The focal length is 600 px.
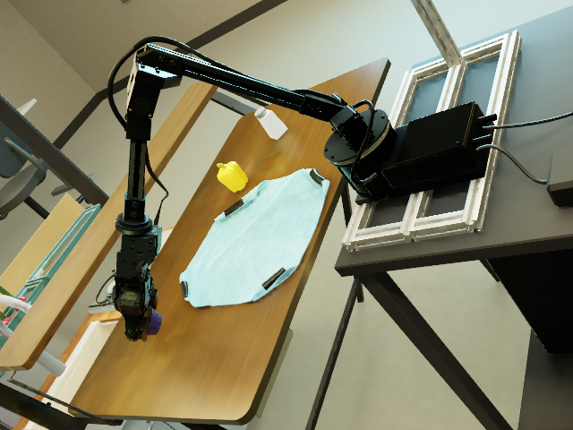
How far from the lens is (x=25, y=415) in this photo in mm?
991

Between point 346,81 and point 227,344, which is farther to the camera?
point 346,81

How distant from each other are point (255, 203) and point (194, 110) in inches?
12.74

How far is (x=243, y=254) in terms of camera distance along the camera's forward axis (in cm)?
102.2

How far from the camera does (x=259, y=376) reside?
785 millimetres

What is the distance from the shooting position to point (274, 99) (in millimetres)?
745

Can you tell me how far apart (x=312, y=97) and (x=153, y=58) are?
19.9 cm

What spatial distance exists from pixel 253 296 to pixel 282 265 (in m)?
0.066

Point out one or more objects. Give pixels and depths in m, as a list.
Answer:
- light blue cloth (286, 213): 1.029 m
- yellow bell pepper (226, 174): 1.181 m
- white shaker (268, 121): 1.256 m

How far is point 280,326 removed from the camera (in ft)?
2.724

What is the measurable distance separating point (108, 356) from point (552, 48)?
2.876ft

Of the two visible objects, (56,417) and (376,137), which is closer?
(376,137)

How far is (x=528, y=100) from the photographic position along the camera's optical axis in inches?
31.78

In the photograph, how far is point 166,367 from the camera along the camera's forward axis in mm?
930

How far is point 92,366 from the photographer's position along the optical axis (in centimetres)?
107.4

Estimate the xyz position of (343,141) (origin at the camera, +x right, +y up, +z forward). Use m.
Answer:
(0.077, 0.098, 0.807)

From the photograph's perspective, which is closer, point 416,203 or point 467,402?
point 416,203

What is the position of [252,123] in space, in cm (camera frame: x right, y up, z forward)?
(-8.2, 21.9, 143.0)
